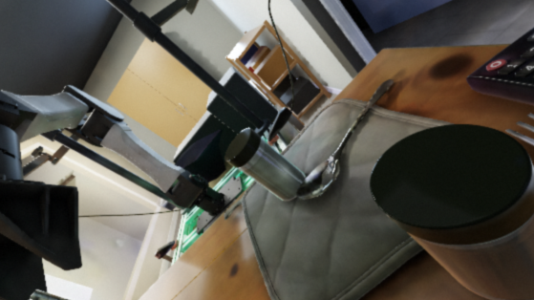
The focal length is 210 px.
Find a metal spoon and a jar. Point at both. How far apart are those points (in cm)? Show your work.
Metal spoon: at (305, 192), depth ≈ 22.5 cm
Jar: at (283, 180), depth ≈ 23.3 cm
Offset across the image ≈ 2.5 cm
Depth offset = 23.3 - 22.5 = 0.8 cm
Total distance = √(offset across the image² + depth offset²) = √(2.5² + 0.8²) = 2.6 cm
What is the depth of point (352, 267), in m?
0.160
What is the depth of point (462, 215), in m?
0.065
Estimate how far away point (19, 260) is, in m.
0.219
